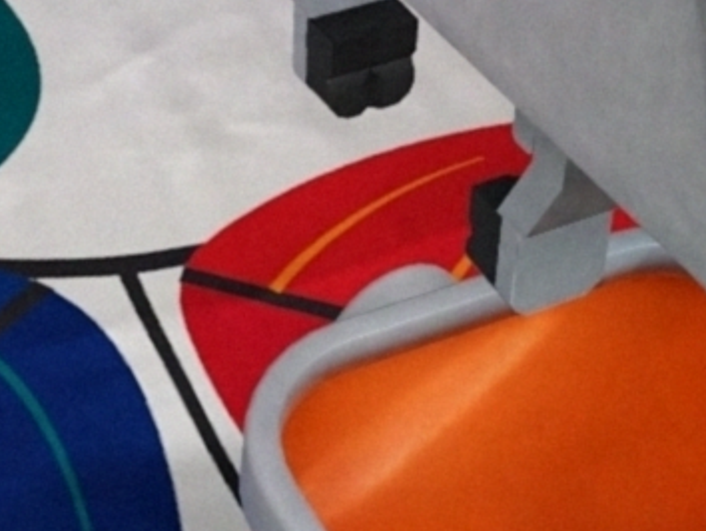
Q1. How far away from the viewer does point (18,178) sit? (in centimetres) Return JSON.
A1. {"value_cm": 63.8}

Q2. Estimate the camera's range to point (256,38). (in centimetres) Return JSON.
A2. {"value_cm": 69.4}

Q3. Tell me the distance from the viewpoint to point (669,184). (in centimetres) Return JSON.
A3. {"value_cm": 26.3}

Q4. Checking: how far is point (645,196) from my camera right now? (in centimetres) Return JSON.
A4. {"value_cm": 26.9}

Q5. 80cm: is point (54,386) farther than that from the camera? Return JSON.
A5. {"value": false}

